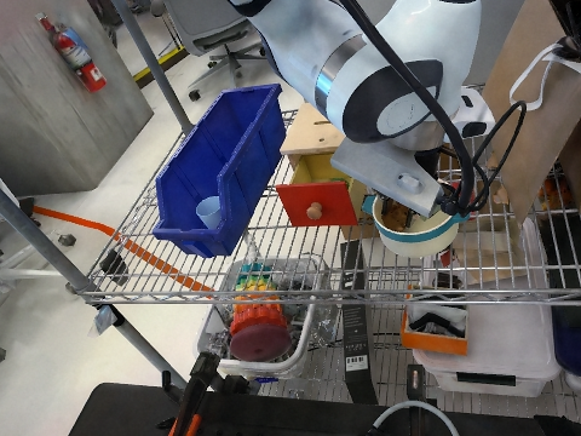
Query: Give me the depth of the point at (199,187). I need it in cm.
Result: 89.9 centimeters.
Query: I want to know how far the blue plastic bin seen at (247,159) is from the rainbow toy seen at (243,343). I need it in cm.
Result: Around 50.0 centimeters, point to point.
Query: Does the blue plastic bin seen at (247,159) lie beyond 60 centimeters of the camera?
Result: Yes.
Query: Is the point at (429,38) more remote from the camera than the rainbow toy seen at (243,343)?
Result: No.
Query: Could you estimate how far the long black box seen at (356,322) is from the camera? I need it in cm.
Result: It's 119.2 centimeters away.
